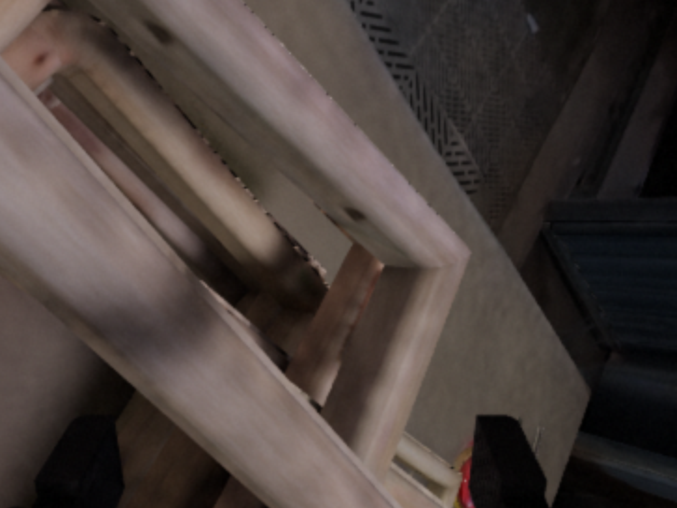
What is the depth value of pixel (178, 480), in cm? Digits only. 41.9
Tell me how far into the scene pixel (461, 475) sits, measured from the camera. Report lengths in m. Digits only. 0.935
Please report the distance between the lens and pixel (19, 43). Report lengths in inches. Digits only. 12.4
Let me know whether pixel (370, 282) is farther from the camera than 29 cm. yes
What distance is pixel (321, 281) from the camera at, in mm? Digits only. 479
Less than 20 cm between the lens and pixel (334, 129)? no
